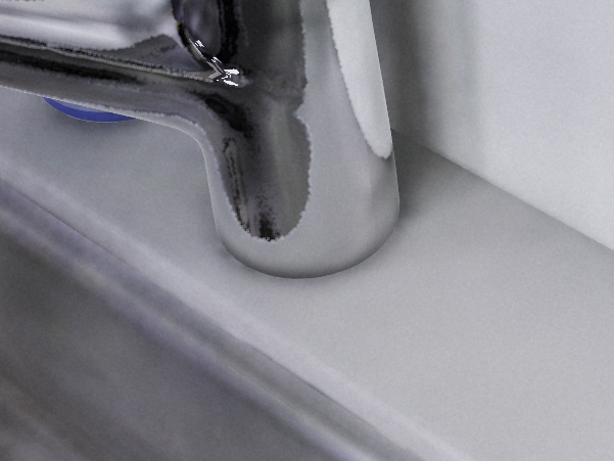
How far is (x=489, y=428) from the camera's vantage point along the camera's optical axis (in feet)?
1.972

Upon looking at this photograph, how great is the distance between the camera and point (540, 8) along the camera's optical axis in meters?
0.599

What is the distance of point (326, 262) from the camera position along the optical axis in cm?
64.6

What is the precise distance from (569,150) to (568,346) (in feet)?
0.199

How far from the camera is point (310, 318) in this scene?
638 mm

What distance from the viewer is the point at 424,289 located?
0.642m

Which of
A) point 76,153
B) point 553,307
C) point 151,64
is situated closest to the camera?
point 151,64

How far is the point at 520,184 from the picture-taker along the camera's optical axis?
2.166 ft

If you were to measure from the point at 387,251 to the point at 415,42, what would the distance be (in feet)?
0.222

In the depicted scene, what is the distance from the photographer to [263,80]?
23.37 inches

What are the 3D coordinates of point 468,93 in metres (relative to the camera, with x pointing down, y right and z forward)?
(-0.044, 0.051, 0.650)

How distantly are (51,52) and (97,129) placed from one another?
0.409 feet

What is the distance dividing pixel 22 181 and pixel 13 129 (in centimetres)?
2.3

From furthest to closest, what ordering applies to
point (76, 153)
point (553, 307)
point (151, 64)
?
point (76, 153) → point (553, 307) → point (151, 64)

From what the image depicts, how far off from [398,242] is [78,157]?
119mm

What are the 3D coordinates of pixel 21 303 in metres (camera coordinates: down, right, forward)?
(0.026, -0.101, 0.722)

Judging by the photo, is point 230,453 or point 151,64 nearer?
point 151,64

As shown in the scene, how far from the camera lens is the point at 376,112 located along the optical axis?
625 millimetres

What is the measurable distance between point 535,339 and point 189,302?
0.115 m

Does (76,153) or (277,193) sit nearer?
(277,193)

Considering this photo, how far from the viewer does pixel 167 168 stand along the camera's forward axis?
27.22 inches

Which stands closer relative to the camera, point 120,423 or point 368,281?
point 368,281

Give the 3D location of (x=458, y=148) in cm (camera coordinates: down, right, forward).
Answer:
(-2.7, 5.0, 67.3)
